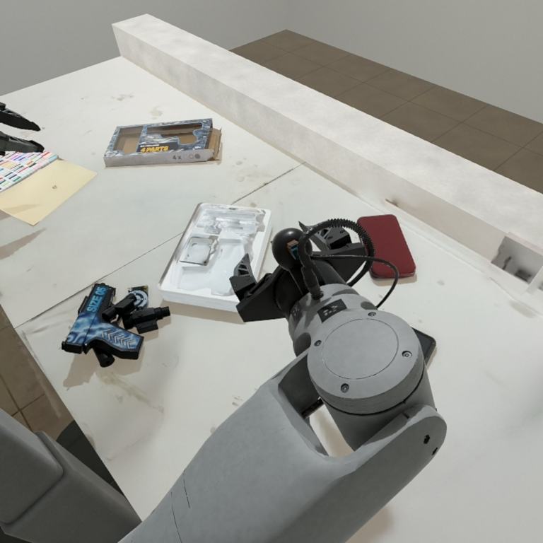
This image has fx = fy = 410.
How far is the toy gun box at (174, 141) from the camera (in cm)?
101.8
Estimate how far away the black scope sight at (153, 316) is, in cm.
63.6
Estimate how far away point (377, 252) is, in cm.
75.1
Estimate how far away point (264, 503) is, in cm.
24.2
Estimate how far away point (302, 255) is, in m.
0.321
